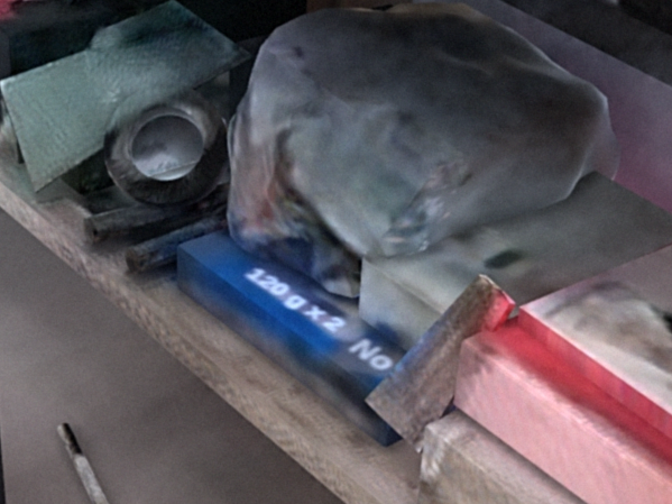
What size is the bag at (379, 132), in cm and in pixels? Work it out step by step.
True size ≈ 21.5 cm
Edges: (227, 203), (546, 56)
Apparent size = √((546 − 227)² + (203 − 56)²) = 351 px
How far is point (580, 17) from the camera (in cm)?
103.0
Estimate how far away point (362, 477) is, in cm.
75.6
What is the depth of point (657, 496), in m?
0.632
